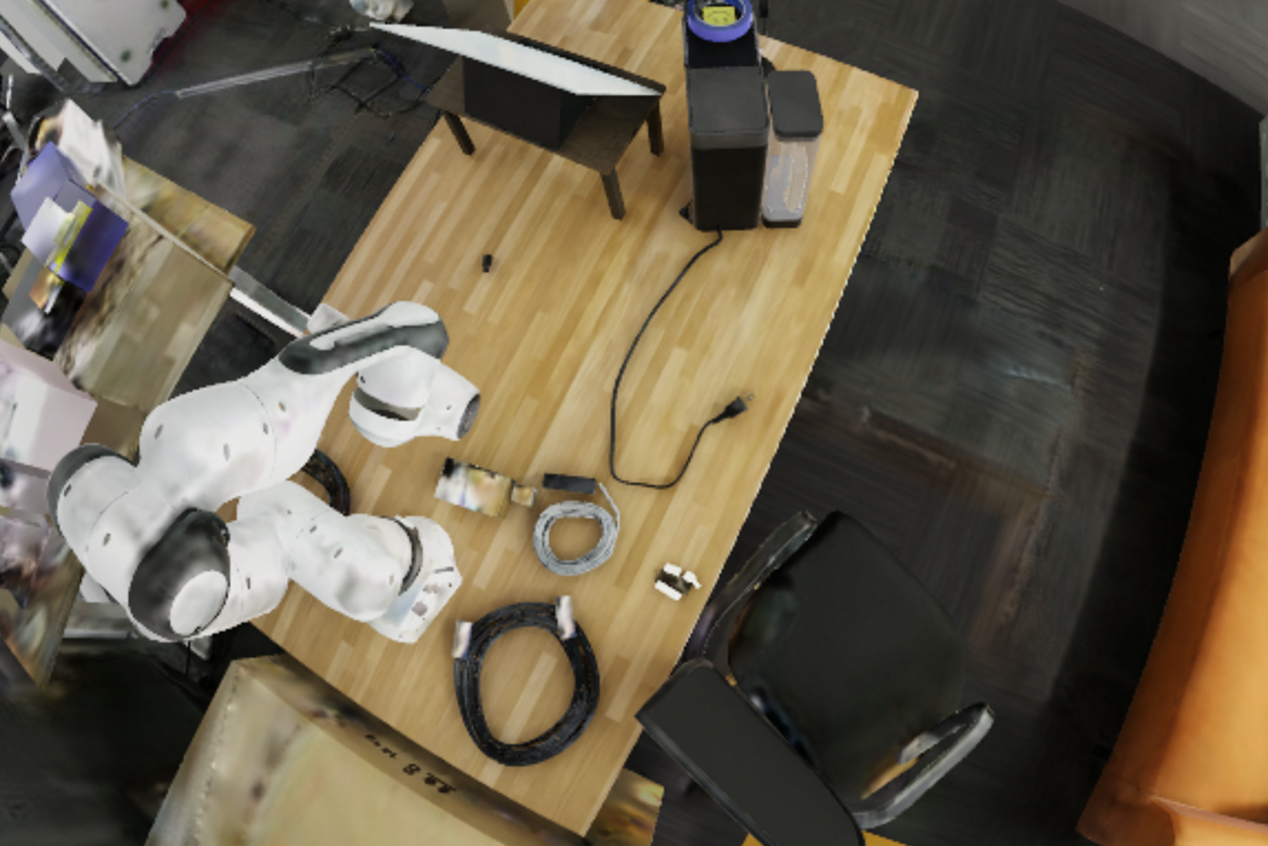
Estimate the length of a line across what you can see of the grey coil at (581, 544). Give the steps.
Real size ~ 11.8 cm
Endpoints: (563, 503), (593, 569)
Size in the image = sqrt((593 - 563)**2 + (569 - 503)**2) = 72 px
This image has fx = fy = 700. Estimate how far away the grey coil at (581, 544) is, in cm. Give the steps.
Depth = focal length * real size / size in the image = 700 * 11.8 / 72 = 114.7 cm
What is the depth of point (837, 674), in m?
1.240
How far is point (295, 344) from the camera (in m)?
0.655
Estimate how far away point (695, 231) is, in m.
1.281
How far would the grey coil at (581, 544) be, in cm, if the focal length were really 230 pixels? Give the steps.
Depth = focal length * real size / size in the image = 230 * 11.8 / 72 = 37.7 cm
